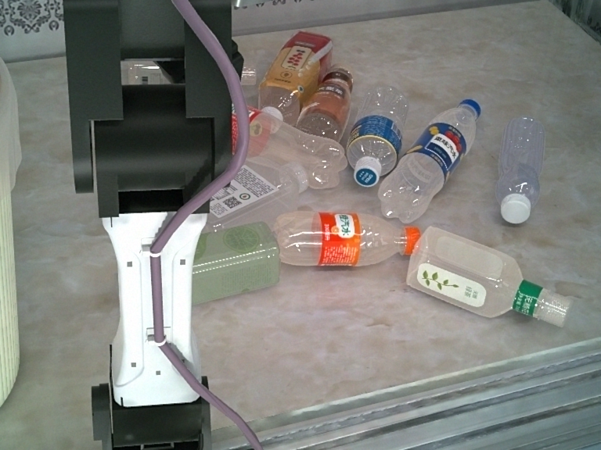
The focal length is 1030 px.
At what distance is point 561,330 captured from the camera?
105.1cm

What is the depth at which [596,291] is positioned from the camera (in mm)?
1102

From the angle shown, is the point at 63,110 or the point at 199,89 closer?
the point at 199,89

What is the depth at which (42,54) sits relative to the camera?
1.425 meters

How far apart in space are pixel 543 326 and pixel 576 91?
497 mm

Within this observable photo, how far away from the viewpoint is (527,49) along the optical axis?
4.993 ft

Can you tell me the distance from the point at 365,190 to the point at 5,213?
504 millimetres

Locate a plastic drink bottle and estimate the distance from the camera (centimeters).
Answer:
(385, 112), 124.3 centimeters

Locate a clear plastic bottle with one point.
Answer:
(439,275)

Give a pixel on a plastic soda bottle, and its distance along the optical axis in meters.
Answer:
(450,146), 1.210 meters

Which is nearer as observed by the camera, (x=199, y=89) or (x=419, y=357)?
(x=199, y=89)

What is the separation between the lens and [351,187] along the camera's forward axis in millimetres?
1224

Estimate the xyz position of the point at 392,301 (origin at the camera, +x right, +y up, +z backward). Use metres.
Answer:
(0.096, -0.080, -1.069)

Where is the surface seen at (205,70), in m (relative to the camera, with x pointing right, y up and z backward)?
(-0.052, 0.085, -0.564)

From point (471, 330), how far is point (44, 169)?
535 millimetres

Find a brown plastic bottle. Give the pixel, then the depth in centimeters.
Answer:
[320,108], 124.0 centimeters

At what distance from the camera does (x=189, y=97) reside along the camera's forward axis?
1.862 feet

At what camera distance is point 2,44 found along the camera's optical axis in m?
1.396

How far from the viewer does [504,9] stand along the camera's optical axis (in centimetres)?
162.1

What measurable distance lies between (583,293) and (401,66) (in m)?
0.493

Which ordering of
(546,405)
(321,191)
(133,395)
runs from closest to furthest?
(133,395) → (546,405) → (321,191)
